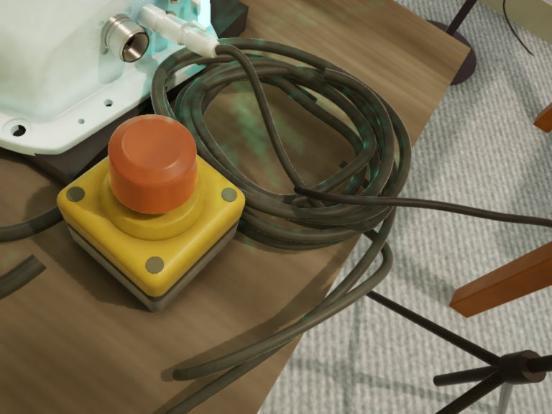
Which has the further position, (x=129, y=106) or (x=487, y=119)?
(x=487, y=119)

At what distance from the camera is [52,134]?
28.2cm

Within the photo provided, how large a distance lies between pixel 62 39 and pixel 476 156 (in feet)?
3.604

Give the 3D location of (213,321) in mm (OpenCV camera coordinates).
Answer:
(-38, 70, 275)

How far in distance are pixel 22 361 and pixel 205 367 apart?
10.1 cm

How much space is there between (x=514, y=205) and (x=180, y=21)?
41.35 inches

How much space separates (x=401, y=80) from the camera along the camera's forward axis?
407 millimetres

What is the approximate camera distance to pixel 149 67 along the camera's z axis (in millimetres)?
320

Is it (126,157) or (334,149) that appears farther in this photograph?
(334,149)

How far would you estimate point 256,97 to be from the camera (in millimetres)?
289

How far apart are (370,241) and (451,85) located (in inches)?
22.03

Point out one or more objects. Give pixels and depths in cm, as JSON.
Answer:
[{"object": "emergency stop button", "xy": [142, 181], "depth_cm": 19.4}]

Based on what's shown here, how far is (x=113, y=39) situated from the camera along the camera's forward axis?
0.267m

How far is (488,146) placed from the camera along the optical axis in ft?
3.847

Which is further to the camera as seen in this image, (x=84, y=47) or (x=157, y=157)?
(x=84, y=47)

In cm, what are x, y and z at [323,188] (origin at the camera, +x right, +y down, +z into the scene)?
(3.1, -1.2, 29.4)

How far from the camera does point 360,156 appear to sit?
0.310m

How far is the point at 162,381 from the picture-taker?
0.254 m
